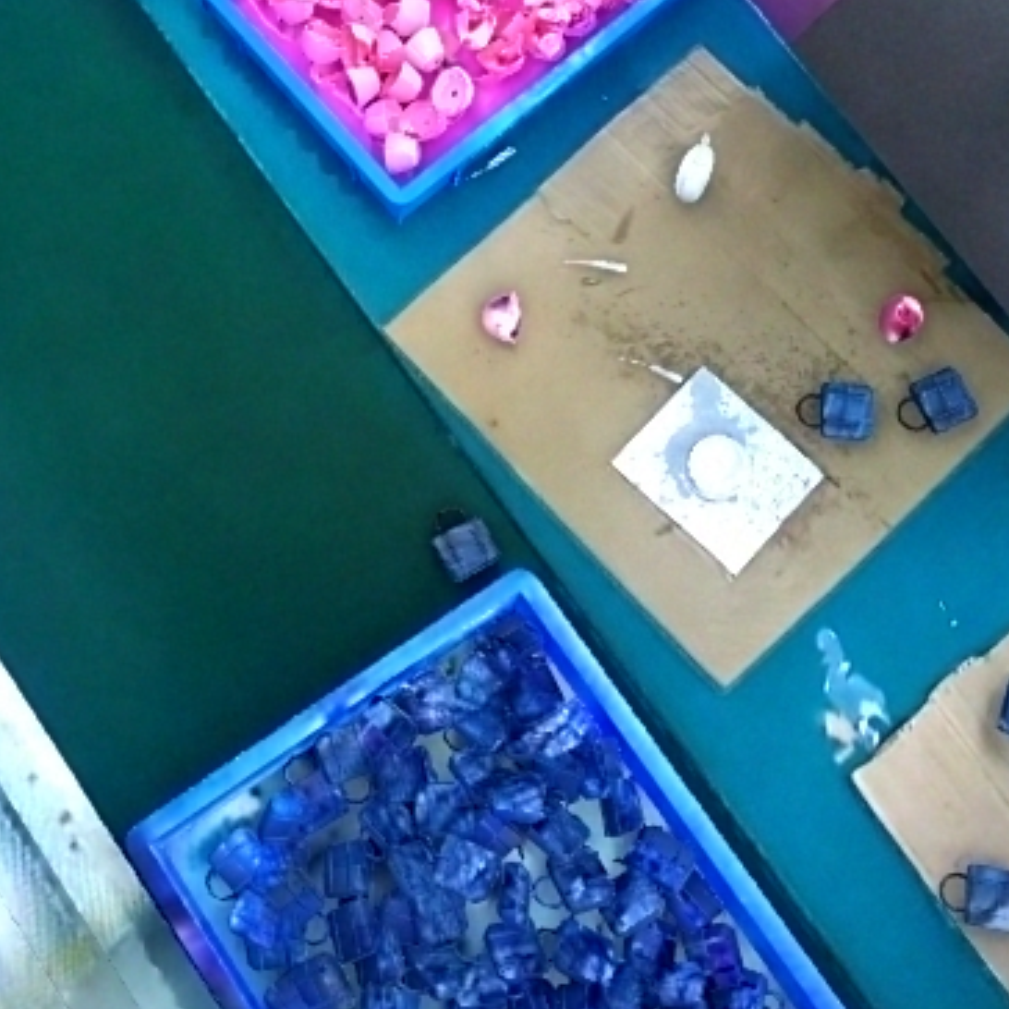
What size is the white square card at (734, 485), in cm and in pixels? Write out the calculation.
Actual span: about 11.8 cm
Opposite edges: (657, 415), (778, 525)
Span in pixels = sqrt((778 - 657)^2 + (525 - 415)^2) = 164 px
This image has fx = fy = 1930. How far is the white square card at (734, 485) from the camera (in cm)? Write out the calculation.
Depth = focal length * actual span / span in pixels = 1930 * 11.8 / 164 = 138.9 cm
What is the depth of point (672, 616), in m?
1.41
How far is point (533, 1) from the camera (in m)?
1.49
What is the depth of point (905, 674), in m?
1.39
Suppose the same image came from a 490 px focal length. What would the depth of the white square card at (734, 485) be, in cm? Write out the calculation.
Depth = focal length * actual span / span in pixels = 490 * 11.8 / 164 = 35.3 cm
